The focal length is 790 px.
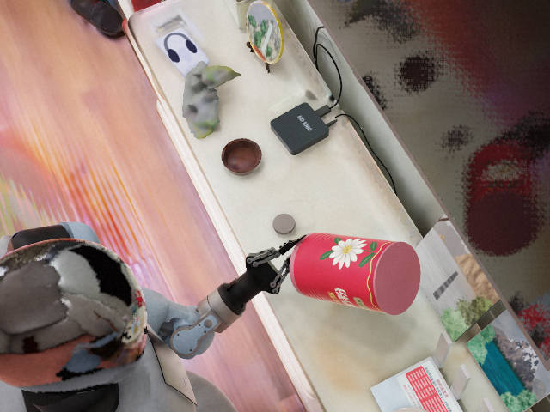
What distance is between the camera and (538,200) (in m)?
1.010

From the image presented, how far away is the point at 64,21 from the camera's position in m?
2.580

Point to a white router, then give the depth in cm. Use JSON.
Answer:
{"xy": [396, 394], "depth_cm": 148.1}

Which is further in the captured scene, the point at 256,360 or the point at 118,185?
the point at 118,185

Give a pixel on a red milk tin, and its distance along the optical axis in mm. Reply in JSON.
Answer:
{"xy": [369, 283], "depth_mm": 1357}

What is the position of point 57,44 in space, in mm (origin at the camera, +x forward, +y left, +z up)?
(2534, 698, 519)

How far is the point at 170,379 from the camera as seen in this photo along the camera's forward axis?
1017 millimetres

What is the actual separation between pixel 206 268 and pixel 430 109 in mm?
1050

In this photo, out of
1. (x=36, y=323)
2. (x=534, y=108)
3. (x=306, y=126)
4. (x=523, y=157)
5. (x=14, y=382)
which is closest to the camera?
(x=36, y=323)

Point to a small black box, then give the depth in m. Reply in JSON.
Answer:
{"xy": [297, 136], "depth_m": 1.765}

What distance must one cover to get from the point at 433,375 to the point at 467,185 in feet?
1.455

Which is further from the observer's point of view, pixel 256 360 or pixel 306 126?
pixel 256 360

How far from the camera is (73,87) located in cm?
244.5

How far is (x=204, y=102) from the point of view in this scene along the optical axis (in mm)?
1786

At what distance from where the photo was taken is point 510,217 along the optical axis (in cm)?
110.8

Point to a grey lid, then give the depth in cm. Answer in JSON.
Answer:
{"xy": [283, 227], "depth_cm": 166.2}

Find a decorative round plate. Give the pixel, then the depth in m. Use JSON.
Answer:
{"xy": [259, 36], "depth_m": 1.840}

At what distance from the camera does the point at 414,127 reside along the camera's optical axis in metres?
1.317

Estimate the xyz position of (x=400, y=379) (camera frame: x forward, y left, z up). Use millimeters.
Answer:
(1491, -237, -328)

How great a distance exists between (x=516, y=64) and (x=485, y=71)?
8.2cm

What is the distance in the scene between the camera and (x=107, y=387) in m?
0.932

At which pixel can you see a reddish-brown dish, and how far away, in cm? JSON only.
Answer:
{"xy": [242, 149], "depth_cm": 177.1}

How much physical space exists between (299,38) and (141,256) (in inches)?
28.47
